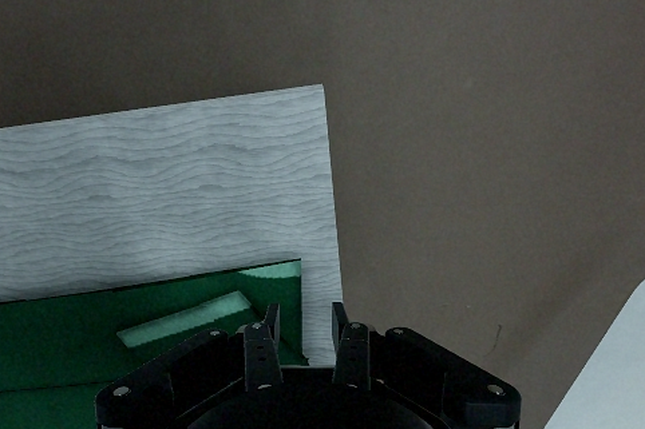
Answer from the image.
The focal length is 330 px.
- end effector to the spot at (600, 66) axial: 5 cm
- end effector to the spot at (598, 104) axial: 6 cm
- the spot at (600, 66) left/right of gripper: Right
